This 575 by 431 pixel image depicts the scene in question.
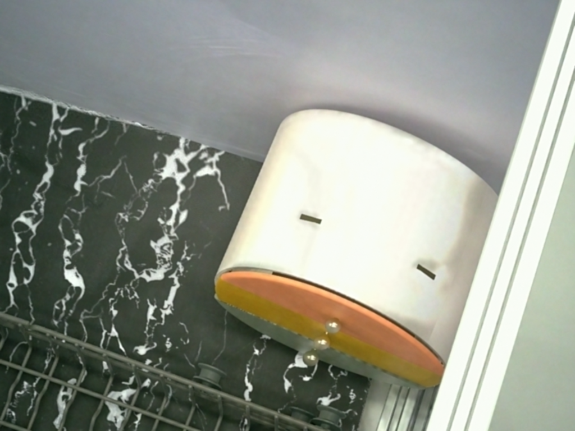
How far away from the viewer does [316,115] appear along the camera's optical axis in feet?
5.96

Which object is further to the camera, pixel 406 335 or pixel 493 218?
pixel 406 335

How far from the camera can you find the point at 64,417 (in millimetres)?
1939

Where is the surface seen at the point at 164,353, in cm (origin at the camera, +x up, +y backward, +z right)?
(-13.9, -197.1, -12.4)

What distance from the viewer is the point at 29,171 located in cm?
203.0

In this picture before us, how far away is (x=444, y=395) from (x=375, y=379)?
102.7 centimetres

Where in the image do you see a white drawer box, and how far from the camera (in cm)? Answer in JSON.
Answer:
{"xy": [373, 298], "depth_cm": 173.1}

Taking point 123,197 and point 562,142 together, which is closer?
point 562,142

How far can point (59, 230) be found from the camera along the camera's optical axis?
201.1 centimetres

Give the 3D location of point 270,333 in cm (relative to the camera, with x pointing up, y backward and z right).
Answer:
(-11.6, -193.3, -1.7)

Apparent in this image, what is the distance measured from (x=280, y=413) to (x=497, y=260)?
0.88 meters

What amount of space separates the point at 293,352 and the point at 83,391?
0.21 m

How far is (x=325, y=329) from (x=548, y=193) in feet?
2.73

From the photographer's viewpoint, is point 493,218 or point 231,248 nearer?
point 493,218

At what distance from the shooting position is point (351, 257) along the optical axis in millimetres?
1738

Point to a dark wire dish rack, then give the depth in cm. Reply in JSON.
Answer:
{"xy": [331, 420], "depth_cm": 186.0}

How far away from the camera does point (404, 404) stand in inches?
77.84

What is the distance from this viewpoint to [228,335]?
1.98 m

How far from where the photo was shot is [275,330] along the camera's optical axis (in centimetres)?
191.1
